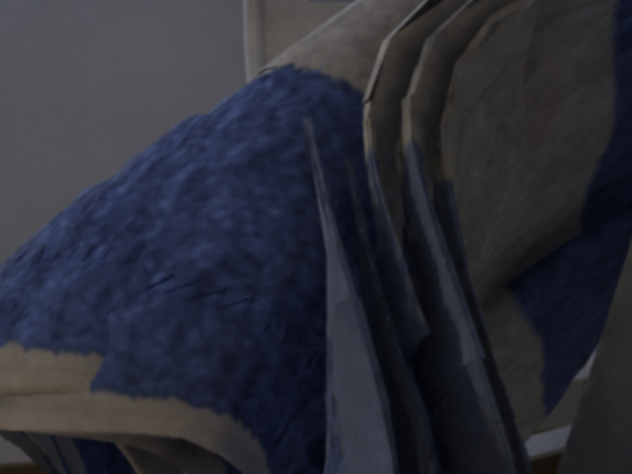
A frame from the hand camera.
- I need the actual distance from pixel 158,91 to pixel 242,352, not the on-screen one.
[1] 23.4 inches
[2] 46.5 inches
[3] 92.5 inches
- 2
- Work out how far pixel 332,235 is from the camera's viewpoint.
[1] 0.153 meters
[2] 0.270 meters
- 1
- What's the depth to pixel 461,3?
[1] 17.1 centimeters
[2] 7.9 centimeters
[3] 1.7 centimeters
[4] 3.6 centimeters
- 1
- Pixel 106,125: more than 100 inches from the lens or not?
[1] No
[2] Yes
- 1
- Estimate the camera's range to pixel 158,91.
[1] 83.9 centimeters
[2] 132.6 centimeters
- 2
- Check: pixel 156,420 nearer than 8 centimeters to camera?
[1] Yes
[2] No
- 2
